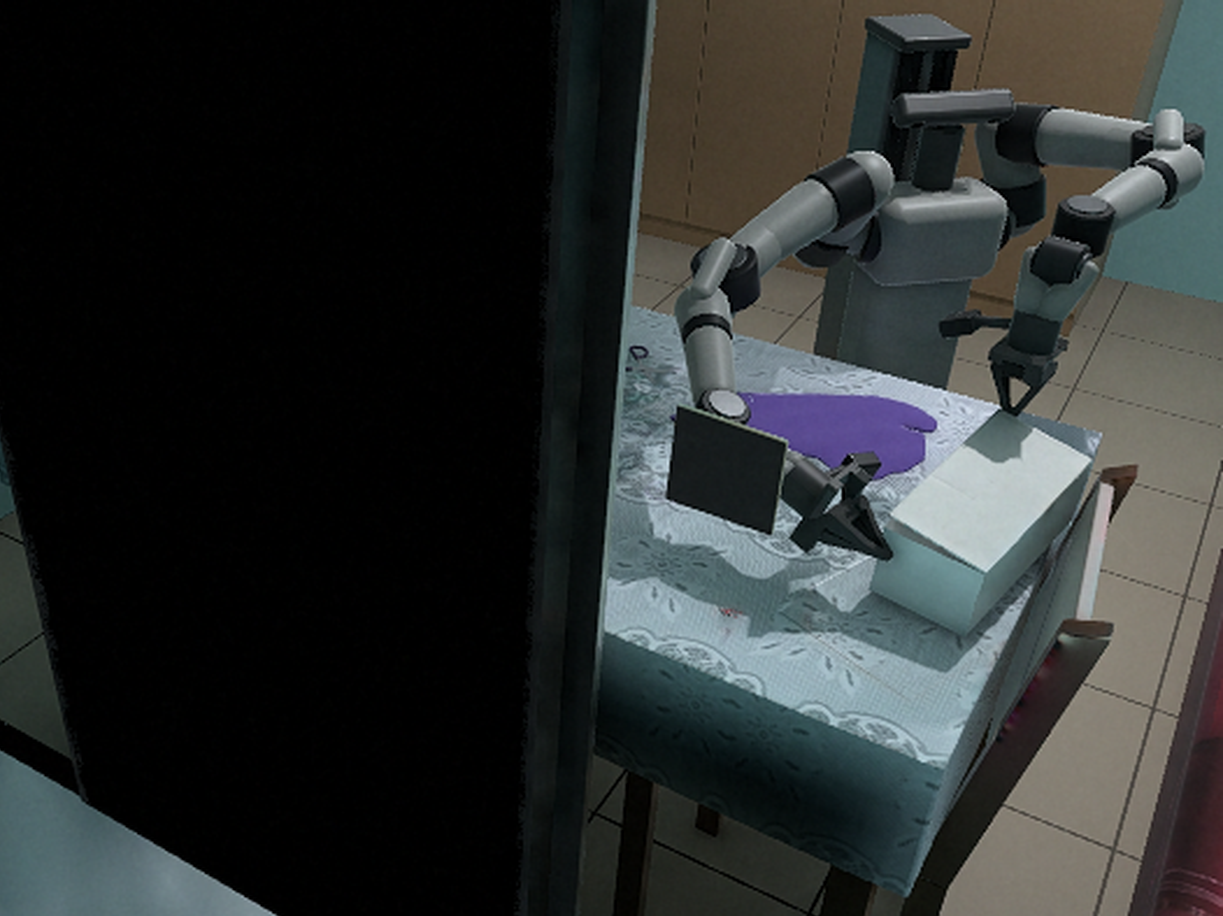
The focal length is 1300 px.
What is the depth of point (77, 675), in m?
2.039
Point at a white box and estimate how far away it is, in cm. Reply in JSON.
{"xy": [959, 559], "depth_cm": 143.7}
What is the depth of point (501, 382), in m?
1.284
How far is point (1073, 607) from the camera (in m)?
1.365
